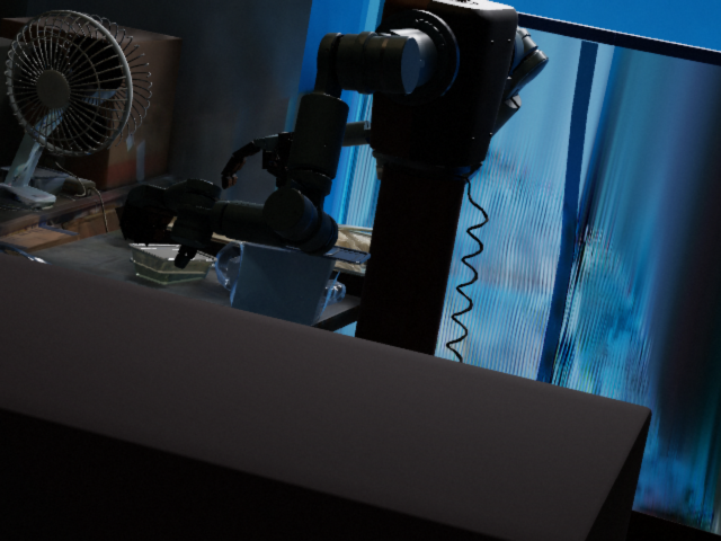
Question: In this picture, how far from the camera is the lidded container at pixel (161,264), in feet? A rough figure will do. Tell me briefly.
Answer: About 11 ft from the camera.

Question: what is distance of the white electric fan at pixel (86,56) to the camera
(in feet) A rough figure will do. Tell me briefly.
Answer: Around 12 ft.

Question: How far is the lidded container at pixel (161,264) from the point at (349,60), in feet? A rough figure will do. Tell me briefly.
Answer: Approximately 2 ft.

